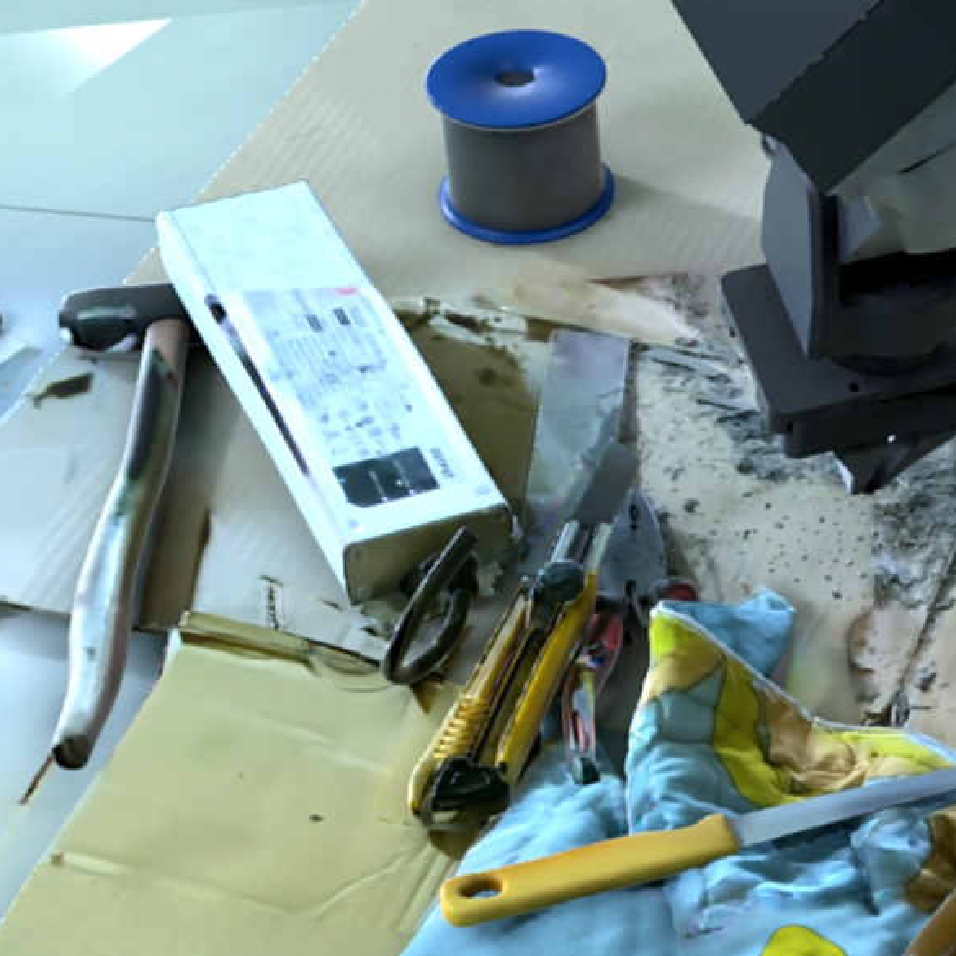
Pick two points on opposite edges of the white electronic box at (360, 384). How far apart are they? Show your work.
Real size ≈ 6.8 cm
Opposite edges: (262, 439), (418, 352)
Size in the image = √((418 − 262)² + (439 − 352)²) = 179 px
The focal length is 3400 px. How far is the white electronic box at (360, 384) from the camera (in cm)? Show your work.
Distance from the camera = focal length × real size / size in the image = 3400 × 6.8 / 179 = 129.2 cm
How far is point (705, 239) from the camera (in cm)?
143.3
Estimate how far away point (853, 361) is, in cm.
117.7
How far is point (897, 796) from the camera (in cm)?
112.1
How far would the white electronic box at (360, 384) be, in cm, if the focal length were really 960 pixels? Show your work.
Distance from the camera = focal length × real size / size in the image = 960 × 6.8 / 179 = 36.5 cm
